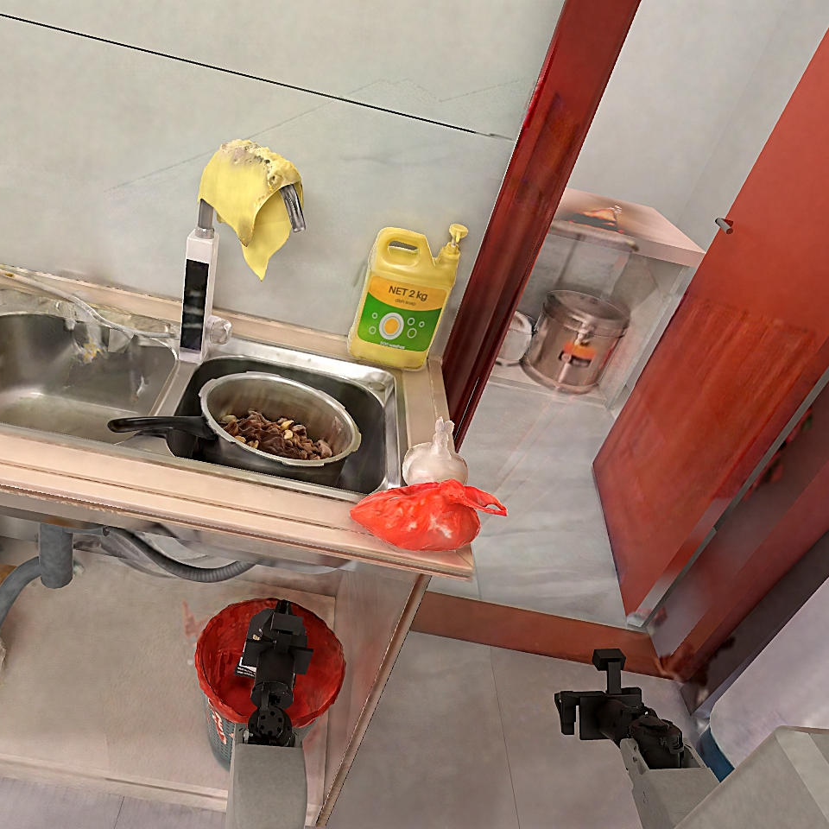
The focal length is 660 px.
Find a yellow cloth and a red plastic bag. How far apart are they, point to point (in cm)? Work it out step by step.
Yellow cloth: pixel (248, 173), depth ≈ 89.6 cm
Red plastic bag: pixel (401, 514), depth ≈ 79.2 cm
Gap in the image plane ≈ 48.8 cm
Depth gap = 89.6 - 79.2 = 10.4 cm
Total distance = √(gap in the image plane² + depth gap²) = √(48.8² + 10.4²) = 49.9 cm
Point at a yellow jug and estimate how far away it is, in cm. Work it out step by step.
Position in the image: (399, 339)
Opposite edges: (386, 365), (421, 234)
Span in pixels = √((421 - 386)² + (365 - 234)²) = 136 px
Physical span ≈ 23.9 cm
Distance from the camera = focal length · physical span / span in pixels = 660 · 23.9 / 136 = 116.0 cm
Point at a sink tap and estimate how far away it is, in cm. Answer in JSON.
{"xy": [198, 292], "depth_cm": 105.4}
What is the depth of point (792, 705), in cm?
133.8
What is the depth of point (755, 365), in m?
1.634
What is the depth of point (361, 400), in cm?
119.7
